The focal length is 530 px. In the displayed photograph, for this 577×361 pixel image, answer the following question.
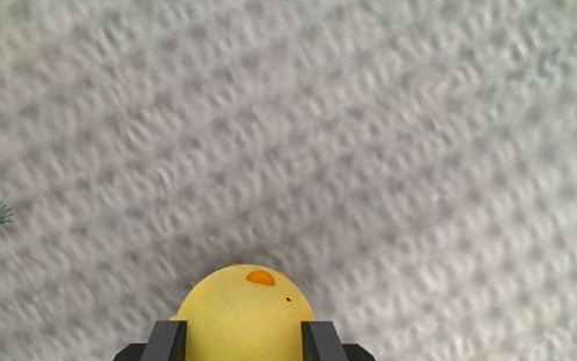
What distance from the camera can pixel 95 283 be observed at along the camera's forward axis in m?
0.139

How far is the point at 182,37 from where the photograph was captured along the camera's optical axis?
5.14 inches

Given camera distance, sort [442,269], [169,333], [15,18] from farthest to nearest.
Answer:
[442,269] > [15,18] > [169,333]

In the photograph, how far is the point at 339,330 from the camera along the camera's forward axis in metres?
0.147

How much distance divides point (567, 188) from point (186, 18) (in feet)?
0.356

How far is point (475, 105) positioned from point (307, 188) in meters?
0.047

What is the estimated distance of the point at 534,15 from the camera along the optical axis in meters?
0.138

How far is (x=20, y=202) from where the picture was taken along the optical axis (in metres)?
0.133

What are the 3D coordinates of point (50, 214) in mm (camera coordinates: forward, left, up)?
(135, 63, -9)

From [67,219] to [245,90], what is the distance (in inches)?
2.29

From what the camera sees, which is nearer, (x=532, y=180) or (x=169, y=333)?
(x=169, y=333)

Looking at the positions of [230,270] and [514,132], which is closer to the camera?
[230,270]

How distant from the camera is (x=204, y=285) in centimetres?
11.6

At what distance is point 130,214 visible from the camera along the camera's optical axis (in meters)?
0.137

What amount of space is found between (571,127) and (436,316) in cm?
6.0

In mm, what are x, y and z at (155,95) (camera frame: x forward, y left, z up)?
(132, 34, 21)

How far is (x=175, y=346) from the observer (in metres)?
0.097

